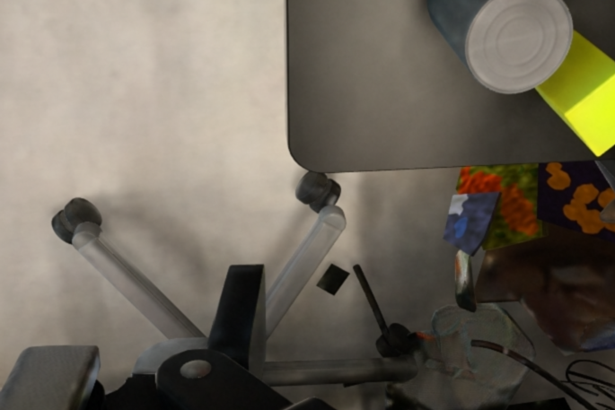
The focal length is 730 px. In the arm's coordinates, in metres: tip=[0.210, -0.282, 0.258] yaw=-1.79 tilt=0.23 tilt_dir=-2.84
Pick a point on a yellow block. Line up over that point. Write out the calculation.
Yellow block: pixel (576, 85)
Going straight down, the gripper lands at: (342, 16)
Offset right in the picture ≈ 0.094 m
Offset up in the picture ≈ -0.016 m
Picture right, in the arm's axes = (cos(yaw), sin(yaw)) = (cos(-1.79), sin(-1.79)) = (-0.217, -0.976)
Picture up, in the arm's axes = (-sin(yaw), cos(yaw)) = (0.976, -0.217)
Move = offset right × picture right + offset up × picture up = 0.094 × (-0.217, -0.976) + (-0.016) × (0.976, -0.217) = (-0.036, -0.088) m
Goal = tip + move = (0.210, -0.282) + (-0.036, -0.088) = (0.174, -0.370) m
Distance to move = √((-0.036)² + (-0.088)²) = 0.095 m
Lined up before the move (within 0.02 m)? 0.095 ≥ 0.02, so no
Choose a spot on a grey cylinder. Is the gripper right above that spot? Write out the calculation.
Grey cylinder: pixel (522, 21)
Going straight down, the gripper lands at: (342, 16)
Offset right in the picture ≈ 0.060 m
Offset up in the picture ≈ 0.017 m
Picture right, in the arm's axes = (cos(yaw), sin(yaw)) = (cos(-1.79), sin(-1.79)) = (-0.217, -0.976)
Picture up, in the arm's axes = (-sin(yaw), cos(yaw)) = (0.976, -0.217)
Move = offset right × picture right + offset up × picture up = 0.060 × (-0.217, -0.976) + 0.017 × (0.976, -0.217) = (0.004, -0.062) m
Goal = tip + move = (0.210, -0.282) + (0.004, -0.062) = (0.214, -0.344) m
Distance to move = √(0.004² + (-0.062)²) = 0.062 m
Lined up (within 0.02 m)? 0.062 ≥ 0.02, so no
